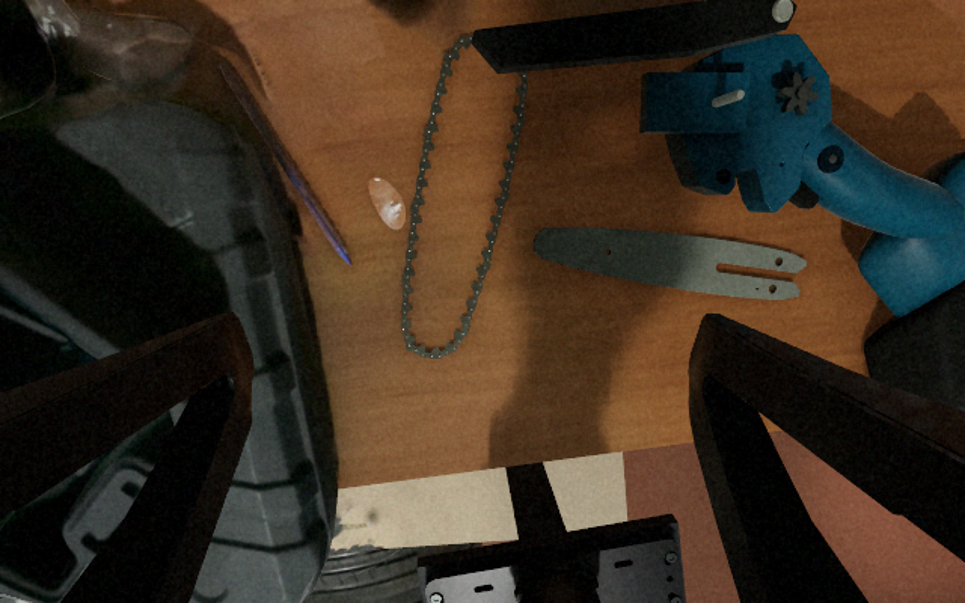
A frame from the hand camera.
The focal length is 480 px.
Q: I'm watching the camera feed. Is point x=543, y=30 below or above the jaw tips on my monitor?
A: above
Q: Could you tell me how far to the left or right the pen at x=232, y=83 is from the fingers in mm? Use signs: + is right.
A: -157
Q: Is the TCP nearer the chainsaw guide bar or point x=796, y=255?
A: chainsaw guide bar
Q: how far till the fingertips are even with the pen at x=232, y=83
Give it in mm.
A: 263
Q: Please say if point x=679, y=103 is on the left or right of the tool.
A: right
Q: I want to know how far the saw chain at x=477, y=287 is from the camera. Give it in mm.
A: 344
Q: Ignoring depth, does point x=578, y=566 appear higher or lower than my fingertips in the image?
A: lower
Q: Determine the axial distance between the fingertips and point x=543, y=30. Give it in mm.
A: 177
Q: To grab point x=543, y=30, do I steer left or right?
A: right
